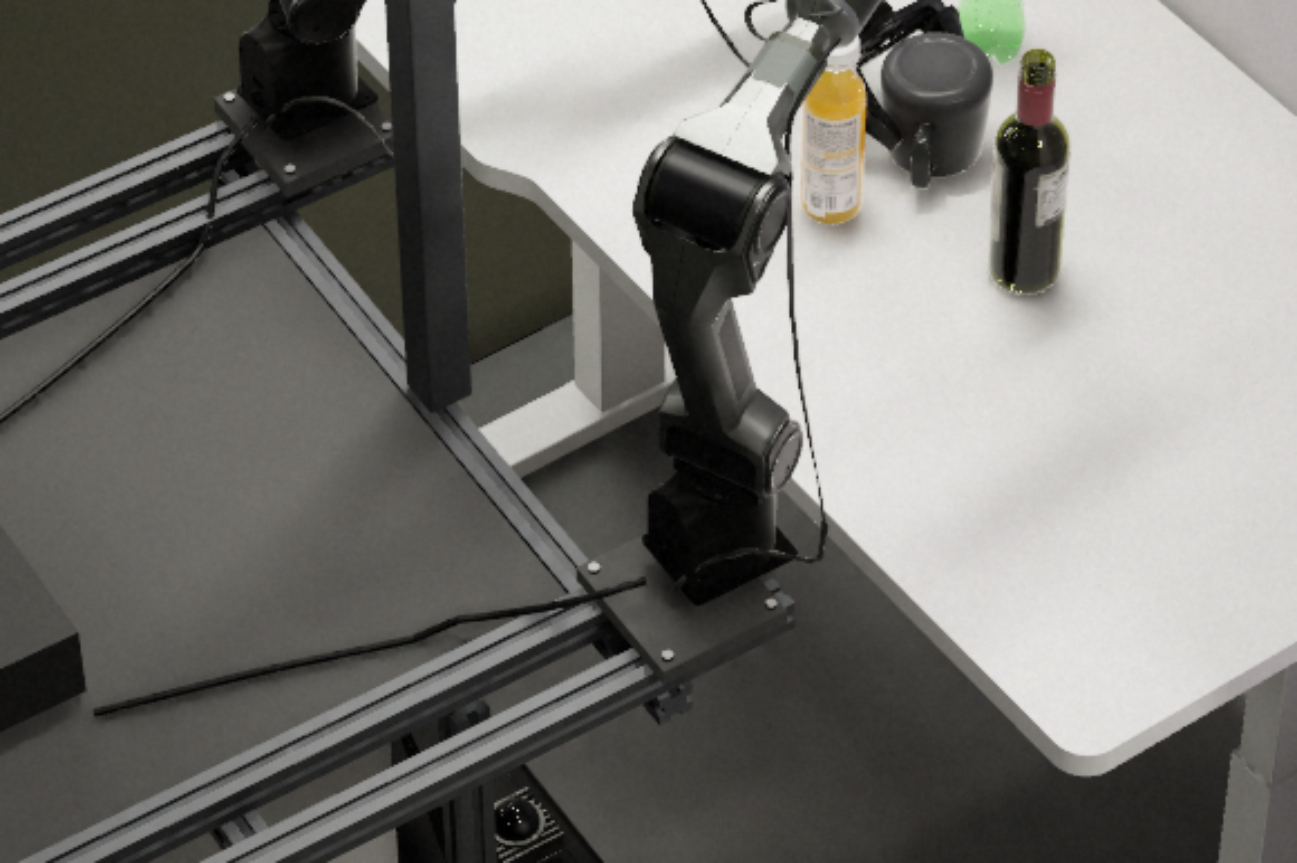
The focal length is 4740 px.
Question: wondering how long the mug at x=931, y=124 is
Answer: Around 0.4 feet long.

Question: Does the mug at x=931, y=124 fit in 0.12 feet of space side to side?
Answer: No

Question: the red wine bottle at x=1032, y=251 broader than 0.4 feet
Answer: No

